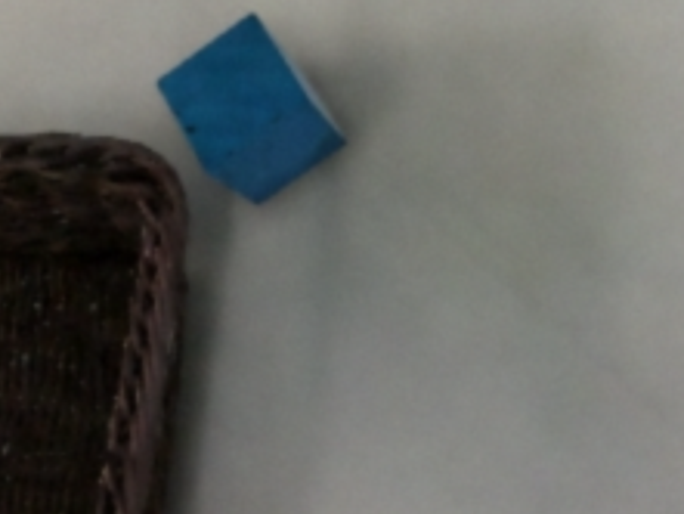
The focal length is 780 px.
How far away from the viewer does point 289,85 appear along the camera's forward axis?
0.30 m

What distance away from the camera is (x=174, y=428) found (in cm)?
33.6

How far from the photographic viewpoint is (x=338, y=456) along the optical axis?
0.32m

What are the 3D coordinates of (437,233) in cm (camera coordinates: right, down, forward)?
(4.0, -1.0, 32.3)

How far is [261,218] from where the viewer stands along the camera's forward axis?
0.35 meters

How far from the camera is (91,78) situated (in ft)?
1.29

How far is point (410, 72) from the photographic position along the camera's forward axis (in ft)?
1.12

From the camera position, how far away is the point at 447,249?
320 mm

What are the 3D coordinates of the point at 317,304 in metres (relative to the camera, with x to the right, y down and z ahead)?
(-0.010, 0.020, 0.333)

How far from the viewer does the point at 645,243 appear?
297 millimetres

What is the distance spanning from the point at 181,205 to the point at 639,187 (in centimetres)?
17.7

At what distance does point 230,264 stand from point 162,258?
0.07 meters

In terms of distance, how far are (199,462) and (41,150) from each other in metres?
0.14

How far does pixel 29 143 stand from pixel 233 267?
0.10 m

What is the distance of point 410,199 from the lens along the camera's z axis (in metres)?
0.33

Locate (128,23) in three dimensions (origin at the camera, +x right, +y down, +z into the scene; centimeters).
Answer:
(-10.6, -11.7, 39.3)
